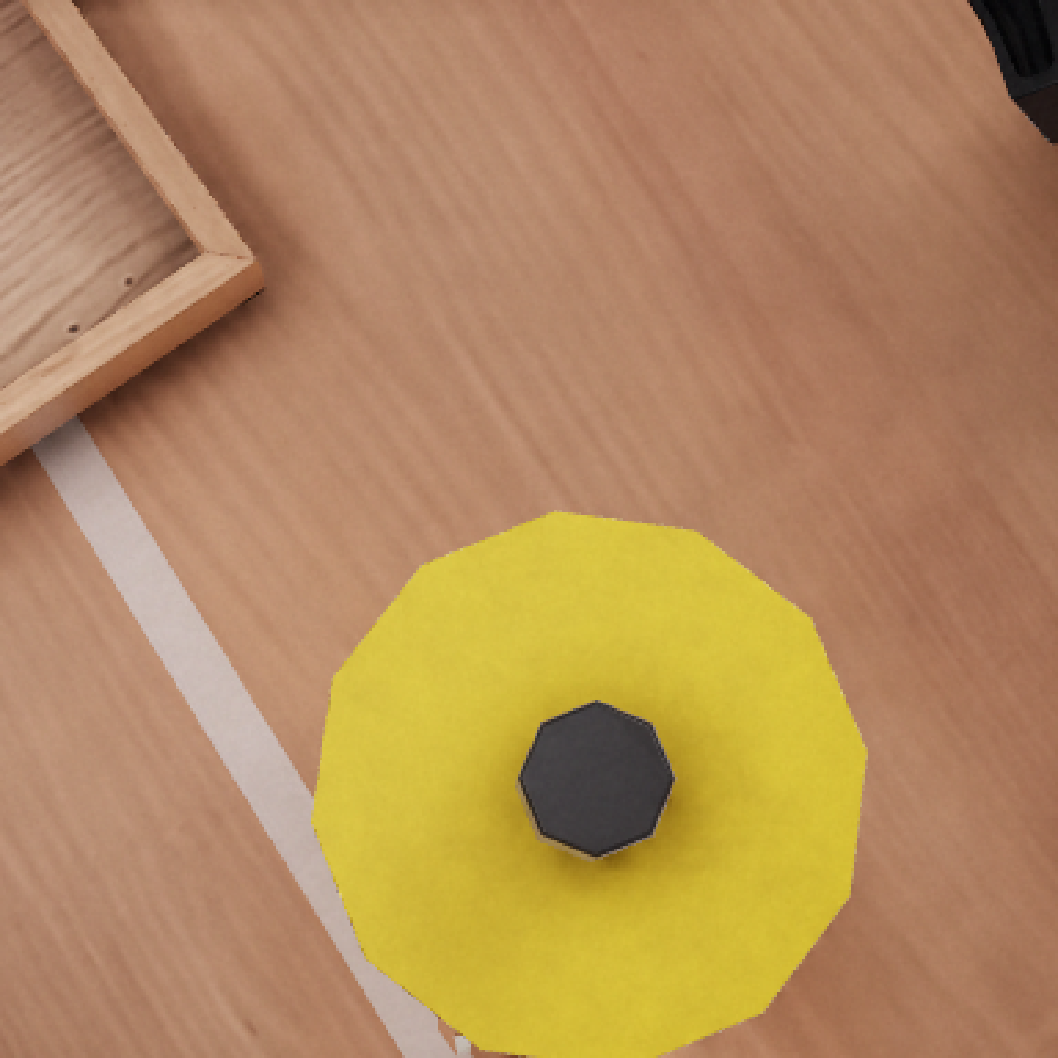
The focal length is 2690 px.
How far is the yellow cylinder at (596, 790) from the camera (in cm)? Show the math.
Actual span ~ 7.8 cm
Endpoints: (323, 754), (858, 826)
Span in pixels = sqrt((858 - 323)**2 + (826 - 754)**2) = 540 px
Depth = focal length * actual span / span in pixels = 2690 * 7.8 / 540 = 38.9 cm
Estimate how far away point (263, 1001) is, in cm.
55.3
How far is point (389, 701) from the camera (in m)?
0.387
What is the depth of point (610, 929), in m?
0.383
